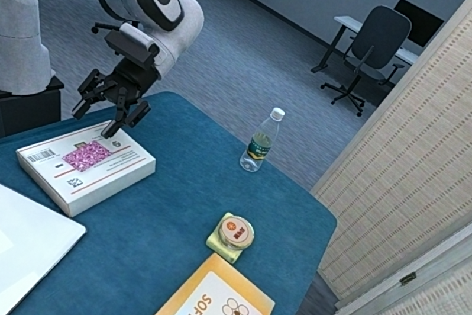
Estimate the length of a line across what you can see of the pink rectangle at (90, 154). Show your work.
Physical size ~ 8.2 cm
Edges: (70, 165), (104, 147)
Size in the image = sqrt((104 - 70)**2 + (165 - 147)**2) = 38 px
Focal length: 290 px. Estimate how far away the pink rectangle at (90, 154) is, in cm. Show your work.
Distance = focal length * physical size / size in the image = 290 * 8.2 / 38 = 62.6 cm
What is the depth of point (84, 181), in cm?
56.4
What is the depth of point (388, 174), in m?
1.170
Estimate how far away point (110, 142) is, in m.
0.661
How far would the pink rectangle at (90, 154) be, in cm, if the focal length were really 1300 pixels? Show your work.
Distance = focal length * physical size / size in the image = 1300 * 8.2 / 38 = 280.5 cm
